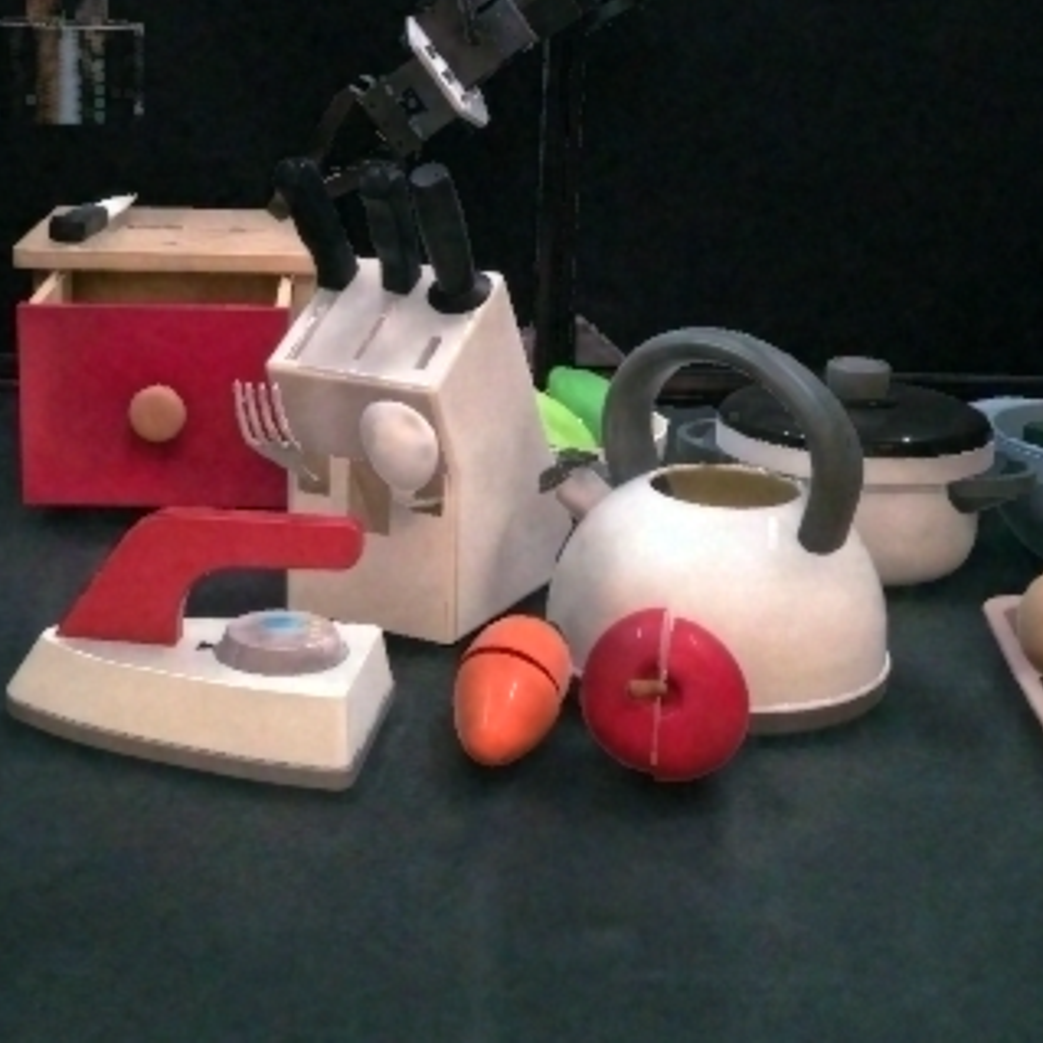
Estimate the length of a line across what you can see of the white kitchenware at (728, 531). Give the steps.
Actual span ≈ 9.8 cm
Edge pixels: (569, 542), (852, 524)
Span in pixels = √((852 − 569)² + (542 − 524)²) = 284 px
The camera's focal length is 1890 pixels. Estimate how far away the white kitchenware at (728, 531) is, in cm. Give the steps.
Distance = focal length × actual span / span in pixels = 1890 × 9.8 / 284 = 65.2 cm
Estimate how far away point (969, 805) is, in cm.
58.0
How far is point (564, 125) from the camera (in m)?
1.041
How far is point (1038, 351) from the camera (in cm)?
109.7
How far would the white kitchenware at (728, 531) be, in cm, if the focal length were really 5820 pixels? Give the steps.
Distance = focal length × actual span / span in pixels = 5820 × 9.8 / 284 = 200.8 cm
